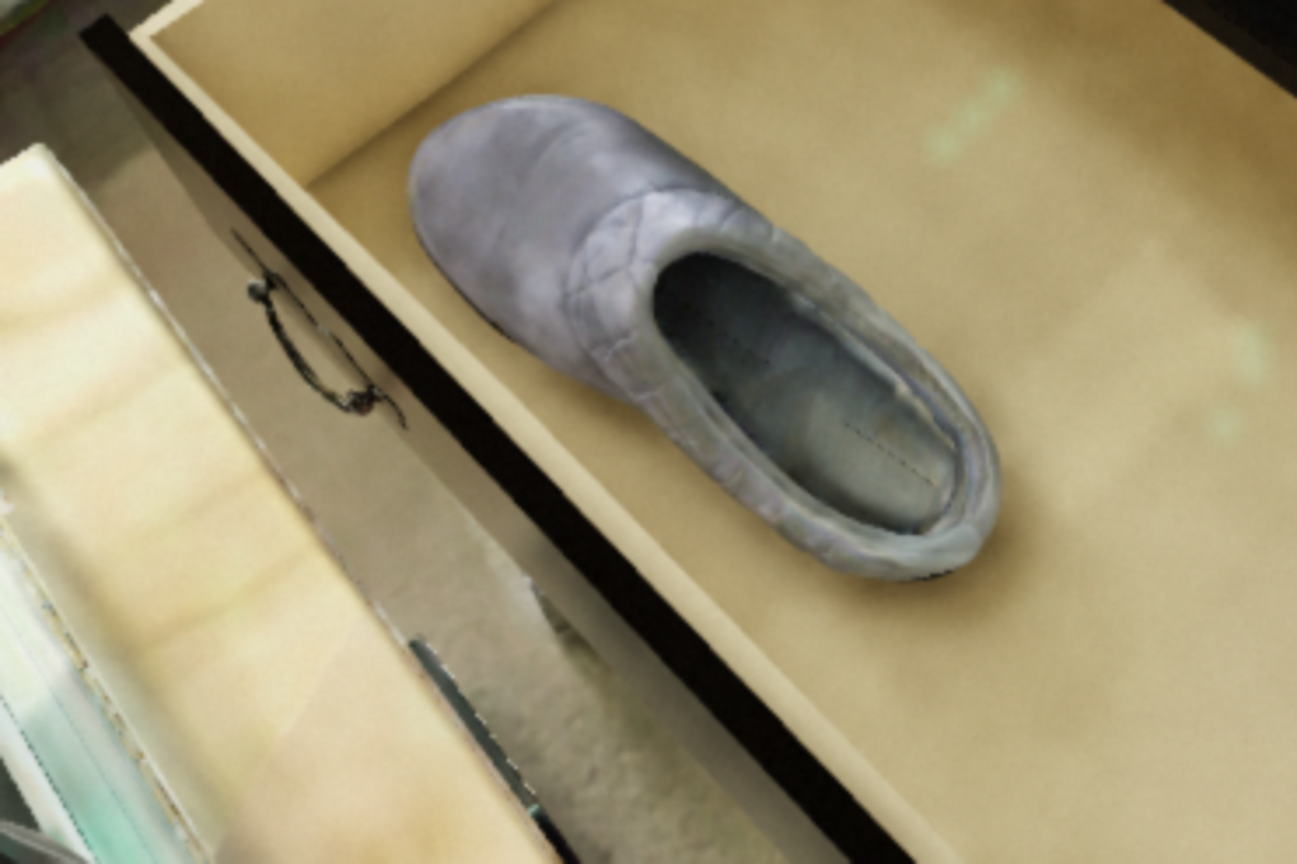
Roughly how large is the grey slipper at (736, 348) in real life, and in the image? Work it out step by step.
Actual span ~ 25.7 cm
Edge pixels: (434, 129), (989, 532)
Span in pixels = sqrt((989 - 434)**2 + (532 - 129)**2) = 686 px
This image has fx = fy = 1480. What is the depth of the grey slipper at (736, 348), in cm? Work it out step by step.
Depth = focal length * actual span / span in pixels = 1480 * 25.7 / 686 = 55.4 cm
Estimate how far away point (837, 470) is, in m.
0.533
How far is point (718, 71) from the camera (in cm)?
64.1
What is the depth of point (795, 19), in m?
0.650
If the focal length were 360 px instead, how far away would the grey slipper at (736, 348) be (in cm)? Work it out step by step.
Depth = focal length * actual span / span in pixels = 360 * 25.7 / 686 = 13.5 cm
